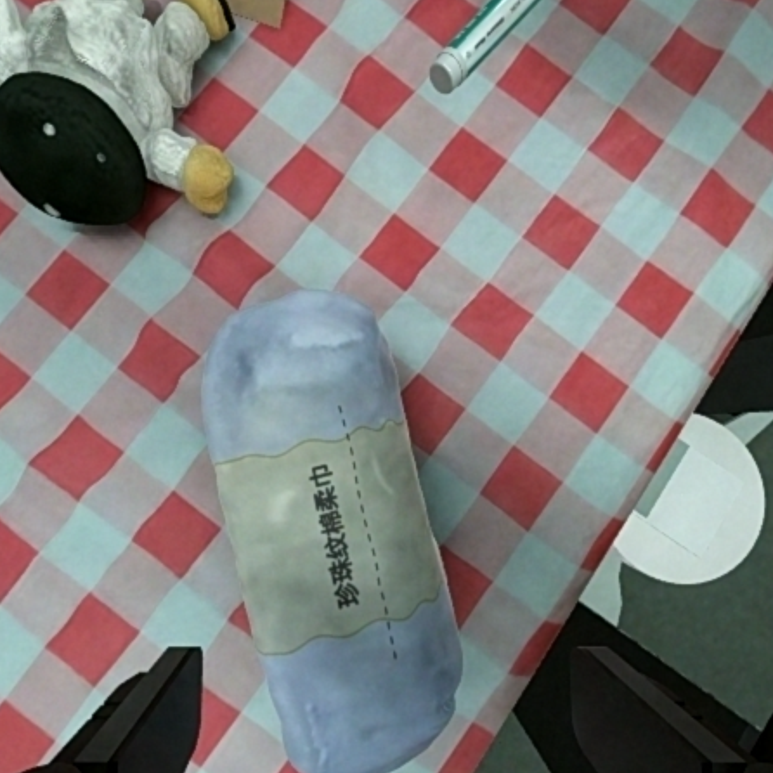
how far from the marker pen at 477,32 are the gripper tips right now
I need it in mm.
About 246 mm from the marker pen at 477,32.
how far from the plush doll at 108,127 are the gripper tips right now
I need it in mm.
About 295 mm from the plush doll at 108,127.
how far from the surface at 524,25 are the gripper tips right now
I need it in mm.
About 420 mm from the surface at 524,25.
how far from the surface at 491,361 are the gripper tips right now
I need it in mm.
About 229 mm from the surface at 491,361.
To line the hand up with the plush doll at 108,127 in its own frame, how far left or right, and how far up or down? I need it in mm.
Go 143 mm to the left and 230 mm up.
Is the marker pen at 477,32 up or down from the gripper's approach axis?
To aim directly at the marker pen at 477,32, the end effector must shift, in its own frame, up.
